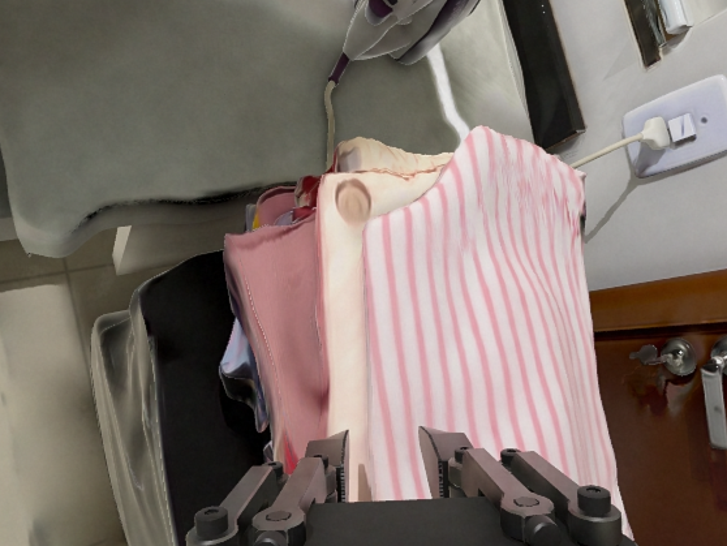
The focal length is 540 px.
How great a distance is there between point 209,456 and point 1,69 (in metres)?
0.39

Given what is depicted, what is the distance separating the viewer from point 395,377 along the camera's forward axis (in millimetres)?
244

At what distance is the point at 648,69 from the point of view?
0.61 metres

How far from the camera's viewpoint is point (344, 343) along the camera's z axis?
0.26m

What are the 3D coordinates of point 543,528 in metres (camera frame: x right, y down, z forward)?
(0.035, 0.049, 0.105)

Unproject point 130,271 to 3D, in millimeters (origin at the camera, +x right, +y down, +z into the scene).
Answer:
(-548, -3, 1295)

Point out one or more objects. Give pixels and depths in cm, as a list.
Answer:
- cream power cord (652, 132): 58.0 cm
- white wall socket (710, 138): 55.6 cm

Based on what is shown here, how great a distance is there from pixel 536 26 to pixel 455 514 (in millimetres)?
724

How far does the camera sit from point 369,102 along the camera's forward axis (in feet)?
2.09

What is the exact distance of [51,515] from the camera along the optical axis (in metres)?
1.17

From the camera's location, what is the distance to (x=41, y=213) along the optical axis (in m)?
0.47

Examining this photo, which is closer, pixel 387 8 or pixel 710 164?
pixel 387 8

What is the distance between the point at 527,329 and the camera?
277 millimetres

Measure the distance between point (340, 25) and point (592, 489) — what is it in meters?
0.63

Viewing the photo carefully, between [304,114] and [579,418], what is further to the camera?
[304,114]

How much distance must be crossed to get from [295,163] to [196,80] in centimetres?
12.7

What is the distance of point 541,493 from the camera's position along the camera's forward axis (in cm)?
12.8

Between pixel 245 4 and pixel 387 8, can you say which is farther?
pixel 245 4
